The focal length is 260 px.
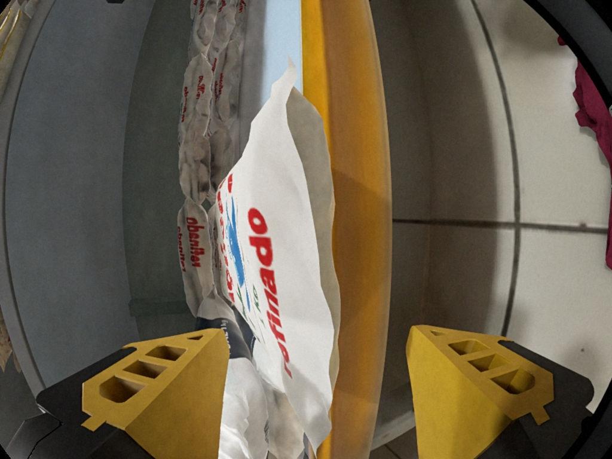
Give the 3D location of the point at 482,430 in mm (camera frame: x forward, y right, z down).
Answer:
(33, 36, 42)

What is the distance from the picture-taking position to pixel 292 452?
15.0 centimetres

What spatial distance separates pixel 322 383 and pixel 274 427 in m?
0.133

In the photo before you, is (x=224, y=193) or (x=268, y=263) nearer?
(x=268, y=263)

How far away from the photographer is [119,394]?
1.71 inches

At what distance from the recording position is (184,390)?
52 mm

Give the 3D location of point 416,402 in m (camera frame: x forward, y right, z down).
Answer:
(0.071, 0.039, 0.061)

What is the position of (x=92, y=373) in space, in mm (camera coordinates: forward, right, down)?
(41, -53, 36)

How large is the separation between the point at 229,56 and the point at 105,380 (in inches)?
16.97

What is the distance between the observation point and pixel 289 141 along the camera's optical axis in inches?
2.38

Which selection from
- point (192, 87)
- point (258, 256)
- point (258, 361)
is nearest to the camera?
point (258, 256)

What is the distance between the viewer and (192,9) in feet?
1.380

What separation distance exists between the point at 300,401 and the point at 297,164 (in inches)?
3.59

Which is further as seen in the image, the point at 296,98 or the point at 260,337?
the point at 260,337

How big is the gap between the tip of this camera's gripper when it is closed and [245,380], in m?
0.091

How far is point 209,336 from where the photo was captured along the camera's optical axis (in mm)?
77

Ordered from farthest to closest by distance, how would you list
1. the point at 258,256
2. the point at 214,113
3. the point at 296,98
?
the point at 214,113
the point at 258,256
the point at 296,98

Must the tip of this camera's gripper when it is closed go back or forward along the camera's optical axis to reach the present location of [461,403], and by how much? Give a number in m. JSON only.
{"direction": "back", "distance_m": 0.045}

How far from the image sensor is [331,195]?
0.079 meters

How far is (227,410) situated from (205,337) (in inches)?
3.56

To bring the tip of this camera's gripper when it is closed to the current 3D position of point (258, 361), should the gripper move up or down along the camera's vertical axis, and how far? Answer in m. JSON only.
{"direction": "down", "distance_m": 0.058}

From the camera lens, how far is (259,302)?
10.7cm

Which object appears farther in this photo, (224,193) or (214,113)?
(214,113)

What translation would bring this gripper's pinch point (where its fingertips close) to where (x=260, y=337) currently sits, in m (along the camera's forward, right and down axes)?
(0.050, -0.031, 0.022)

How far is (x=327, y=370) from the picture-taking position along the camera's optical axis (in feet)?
0.231

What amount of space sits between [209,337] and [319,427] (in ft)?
0.194

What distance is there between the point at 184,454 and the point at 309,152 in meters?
0.091
